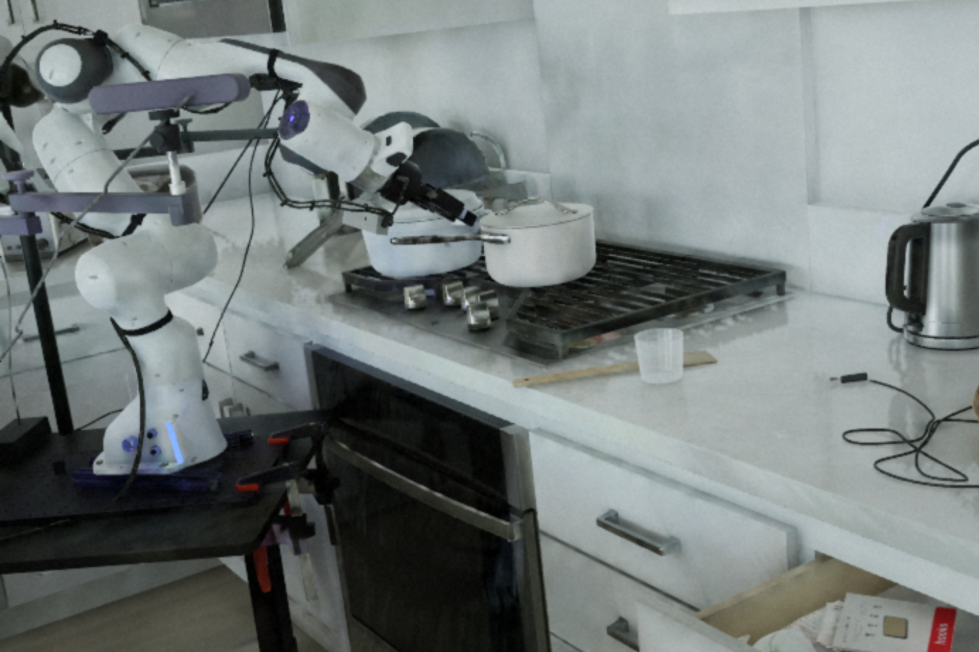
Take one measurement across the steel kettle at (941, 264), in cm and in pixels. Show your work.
Real size ≈ 18.9 cm
Endpoints: (937, 205), (948, 339)
Apparent size = √((948 - 937)² + (339 - 205)²) = 134 px
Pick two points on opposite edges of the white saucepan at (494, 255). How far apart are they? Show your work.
Real size ≈ 9.9 cm
Endpoints: (491, 226), (497, 281)
Apparent size = √((497 - 491)² + (281 - 226)²) = 55 px
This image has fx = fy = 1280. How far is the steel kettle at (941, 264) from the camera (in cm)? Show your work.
Depth = focal length × real size / apparent size = 1280 × 18.9 / 134 = 180.5 cm
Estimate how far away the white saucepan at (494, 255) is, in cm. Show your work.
Depth = focal length × real size / apparent size = 1280 × 9.9 / 55 = 230.4 cm
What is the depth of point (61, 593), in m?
3.391
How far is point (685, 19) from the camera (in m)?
2.298
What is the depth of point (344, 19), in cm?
244.2
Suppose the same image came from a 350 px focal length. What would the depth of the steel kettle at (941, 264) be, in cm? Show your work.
Depth = focal length × real size / apparent size = 350 × 18.9 / 134 = 49.4 cm
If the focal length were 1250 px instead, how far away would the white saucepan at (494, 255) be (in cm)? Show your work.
Depth = focal length × real size / apparent size = 1250 × 9.9 / 55 = 225.0 cm
